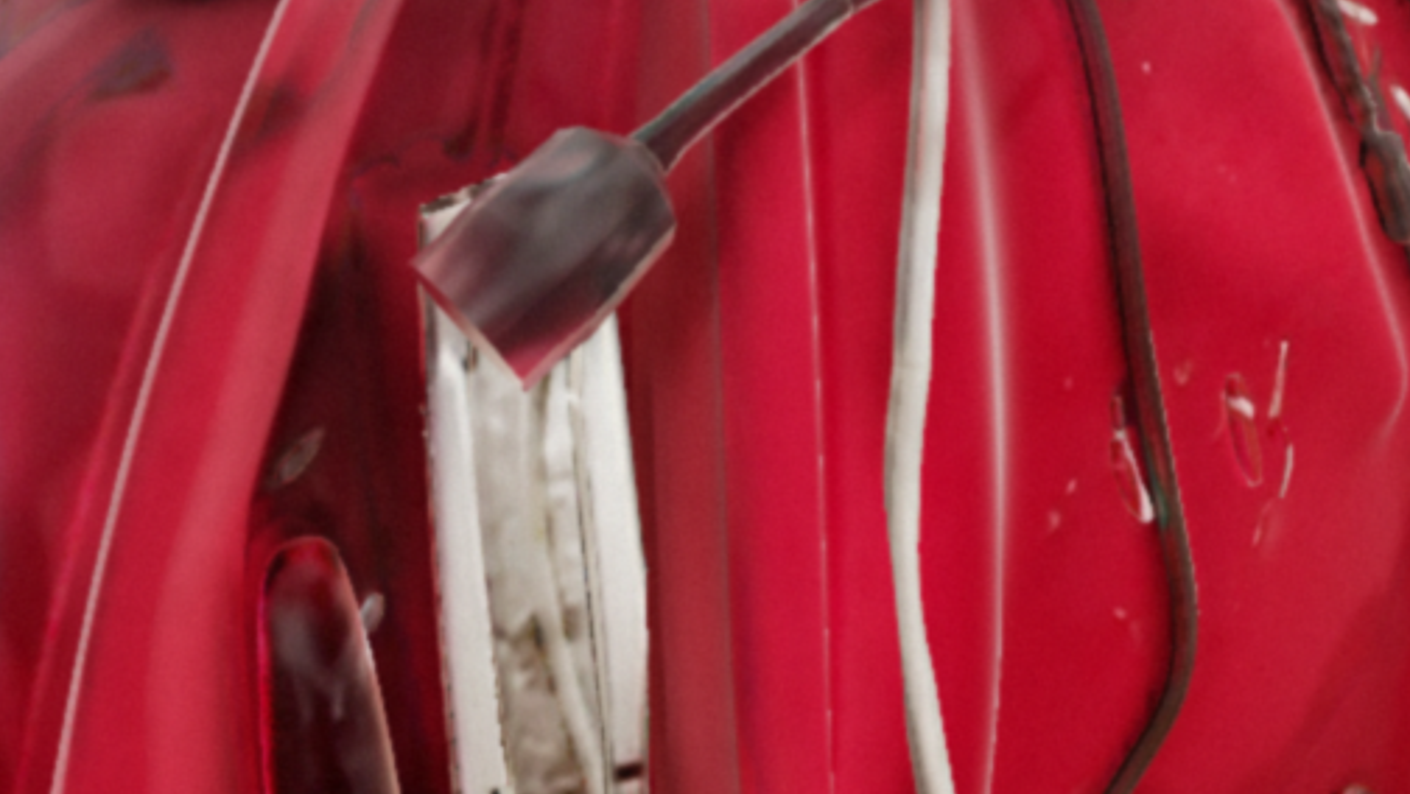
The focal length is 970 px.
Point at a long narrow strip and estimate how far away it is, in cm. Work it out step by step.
Location: (566, 717)
Edges: (447, 759), (648, 745)
Apparent size = √((648 − 447)² + (759 − 745)²) = 201 px
Actual size ≈ 2.3 cm
Depth = focal length × actual size ÷ apparent size = 970 × 2.3 ÷ 201 = 11.1 cm
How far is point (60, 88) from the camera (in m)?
0.092
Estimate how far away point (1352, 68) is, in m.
0.128
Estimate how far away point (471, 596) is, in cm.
9.9
